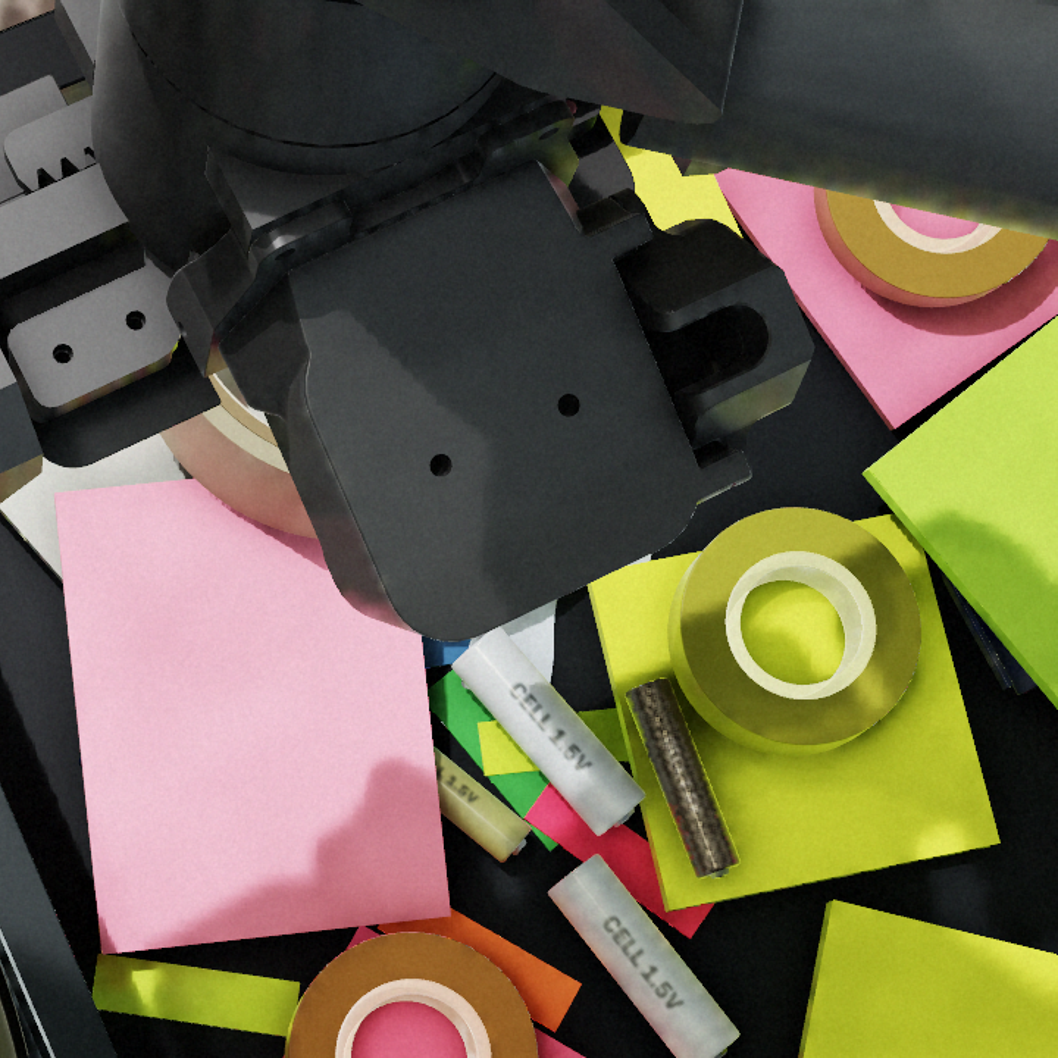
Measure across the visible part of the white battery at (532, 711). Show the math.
Real span ≈ 5.0 cm
Opposite edges: (473, 643), (625, 819)
Span in pixels = sqrt((625 - 473)^2 + (819 - 643)^2) = 233 px
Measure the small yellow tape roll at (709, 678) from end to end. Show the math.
Real span ≈ 5.5 cm
Opposite edges: (705, 721), (882, 543)
Span in pixels = sqrt((882 - 705)^2 + (721 - 543)^2) = 251 px
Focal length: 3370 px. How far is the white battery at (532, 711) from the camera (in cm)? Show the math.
Distance = focal length * real span / span in pixels = 3370 * 5.0 / 233 = 72.3 cm
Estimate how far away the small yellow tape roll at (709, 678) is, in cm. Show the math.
Distance = focal length * real span / span in pixels = 3370 * 5.5 / 251 = 73.8 cm
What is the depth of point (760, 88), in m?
0.394
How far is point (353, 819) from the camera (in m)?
0.729
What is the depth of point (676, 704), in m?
0.734
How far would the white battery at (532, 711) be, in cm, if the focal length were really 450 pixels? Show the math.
Distance = focal length * real span / span in pixels = 450 * 5.0 / 233 = 9.7 cm
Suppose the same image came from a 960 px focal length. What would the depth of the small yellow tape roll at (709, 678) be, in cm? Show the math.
Distance = focal length * real span / span in pixels = 960 * 5.5 / 251 = 21.0 cm
